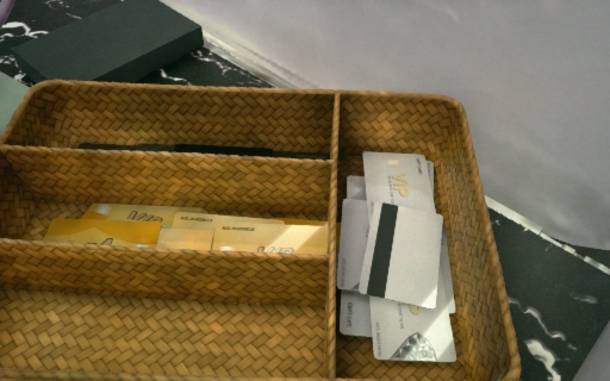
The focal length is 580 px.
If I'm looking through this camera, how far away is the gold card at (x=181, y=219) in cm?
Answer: ~44.8 cm
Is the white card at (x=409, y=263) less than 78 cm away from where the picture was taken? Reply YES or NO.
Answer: YES
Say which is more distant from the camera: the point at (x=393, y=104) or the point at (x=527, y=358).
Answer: the point at (x=393, y=104)
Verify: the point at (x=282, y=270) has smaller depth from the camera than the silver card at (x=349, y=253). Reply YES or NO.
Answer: YES
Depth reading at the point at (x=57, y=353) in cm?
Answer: ~37.6 cm
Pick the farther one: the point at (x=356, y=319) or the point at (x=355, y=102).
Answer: the point at (x=355, y=102)
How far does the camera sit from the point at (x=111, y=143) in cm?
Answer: ~50.9 cm
